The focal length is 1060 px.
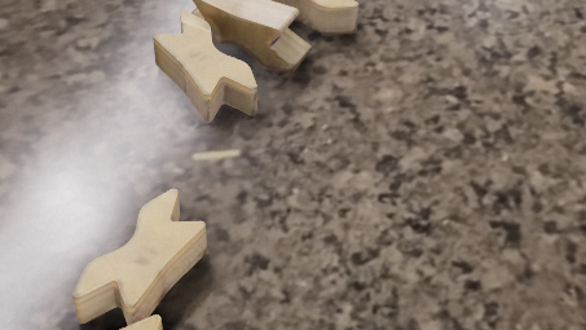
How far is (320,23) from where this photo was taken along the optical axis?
0.490 metres

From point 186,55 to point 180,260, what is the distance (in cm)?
10.6

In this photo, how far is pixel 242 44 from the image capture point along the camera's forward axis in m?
0.476

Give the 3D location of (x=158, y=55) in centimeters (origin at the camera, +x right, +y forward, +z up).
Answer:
(-6.0, 46.9, 4.9)

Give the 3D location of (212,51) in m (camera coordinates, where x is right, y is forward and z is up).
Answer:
(-0.035, 0.459, 0.049)

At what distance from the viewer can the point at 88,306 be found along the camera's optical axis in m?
0.379

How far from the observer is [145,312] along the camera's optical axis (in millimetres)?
382

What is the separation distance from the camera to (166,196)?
1.325 feet

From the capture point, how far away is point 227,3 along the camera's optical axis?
470mm

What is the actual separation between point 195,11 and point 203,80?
0.058 m

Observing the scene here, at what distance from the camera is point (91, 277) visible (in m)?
0.378

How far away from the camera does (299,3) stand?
19.30 inches

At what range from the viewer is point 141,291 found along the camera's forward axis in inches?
14.74

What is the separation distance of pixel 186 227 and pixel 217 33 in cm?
11.8

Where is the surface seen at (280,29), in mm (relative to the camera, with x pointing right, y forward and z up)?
(-6, 458, 59)
